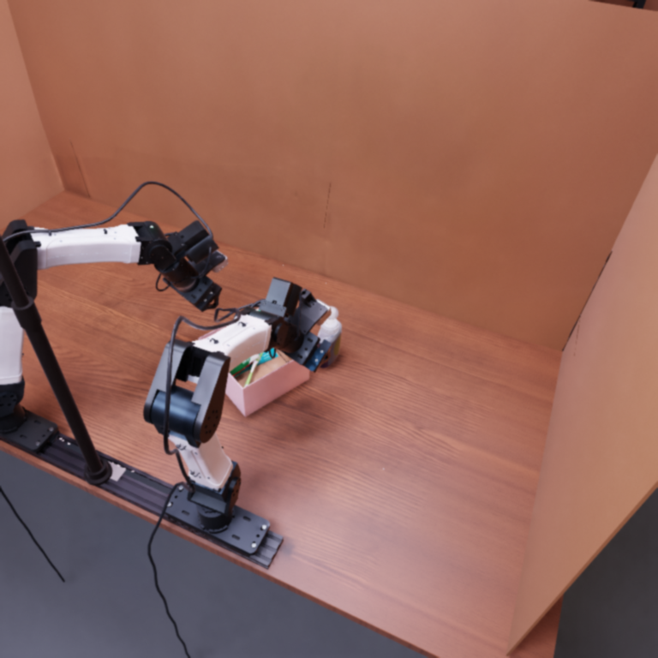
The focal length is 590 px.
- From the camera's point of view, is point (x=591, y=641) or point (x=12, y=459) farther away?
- point (x=12, y=459)
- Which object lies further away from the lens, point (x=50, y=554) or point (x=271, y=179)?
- point (x=50, y=554)
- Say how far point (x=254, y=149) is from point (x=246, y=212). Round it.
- ~0.2 metres
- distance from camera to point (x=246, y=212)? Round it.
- ~1.7 metres
